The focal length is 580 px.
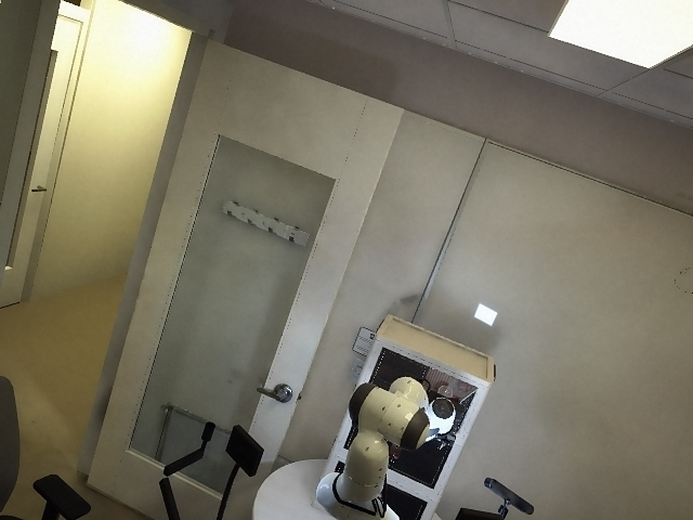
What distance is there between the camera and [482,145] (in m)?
2.46

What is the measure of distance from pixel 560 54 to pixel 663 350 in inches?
53.16

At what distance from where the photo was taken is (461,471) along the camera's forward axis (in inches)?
107.26

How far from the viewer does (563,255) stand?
2.46 metres

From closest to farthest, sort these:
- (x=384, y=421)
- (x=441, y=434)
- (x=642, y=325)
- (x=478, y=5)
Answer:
(x=384, y=421)
(x=478, y=5)
(x=441, y=434)
(x=642, y=325)

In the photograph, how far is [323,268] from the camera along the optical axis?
8.410 feet

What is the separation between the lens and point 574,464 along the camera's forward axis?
101.91 inches

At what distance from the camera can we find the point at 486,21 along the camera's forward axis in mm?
1734

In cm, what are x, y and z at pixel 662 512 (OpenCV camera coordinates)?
(137.8, 110.4, 252.9)

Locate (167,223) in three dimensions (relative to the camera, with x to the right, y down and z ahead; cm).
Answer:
(-84.2, -17.0, 272.2)

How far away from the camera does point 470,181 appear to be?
8.185 ft

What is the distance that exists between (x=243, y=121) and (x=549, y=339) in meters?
1.65

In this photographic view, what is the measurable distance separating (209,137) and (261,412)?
1302mm

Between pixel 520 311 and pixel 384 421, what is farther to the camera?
pixel 520 311

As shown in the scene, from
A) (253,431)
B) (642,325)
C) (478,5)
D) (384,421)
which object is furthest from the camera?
(253,431)

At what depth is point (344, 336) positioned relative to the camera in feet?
9.04

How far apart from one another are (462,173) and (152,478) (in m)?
2.17

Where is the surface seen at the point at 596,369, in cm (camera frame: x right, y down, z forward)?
(107.6, 47.4, 249.9)

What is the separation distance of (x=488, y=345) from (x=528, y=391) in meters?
0.27

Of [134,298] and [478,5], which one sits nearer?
[478,5]

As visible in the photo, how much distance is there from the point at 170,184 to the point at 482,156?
1.41 meters

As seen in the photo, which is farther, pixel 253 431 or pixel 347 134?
pixel 253 431

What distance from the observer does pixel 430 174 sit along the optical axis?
8.319ft
